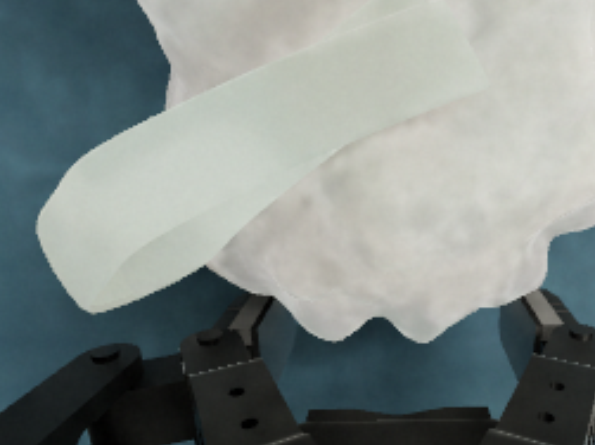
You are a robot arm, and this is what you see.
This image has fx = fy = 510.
Query: nearer the camera? the loofah at (x=330, y=136) or pixel (x=328, y=368)
Result: I'd say the loofah at (x=330, y=136).
Query: Pixel (x=126, y=384) to the loofah at (x=330, y=136), how far?
Result: Around 6.4 cm, point to point.
Query: When you look at this picture and think about how far things are from the camera, which would you say is nearer, pixel (x=555, y=105) or pixel (x=3, y=261)?
Result: That would be pixel (x=555, y=105).
Query: Need the farther of pixel (x=577, y=271) and pixel (x=160, y=136) from the camera.
Result: That's pixel (x=577, y=271).
Query: Pixel (x=126, y=384) is how far from the camera?
Result: It's 10.6 cm away.
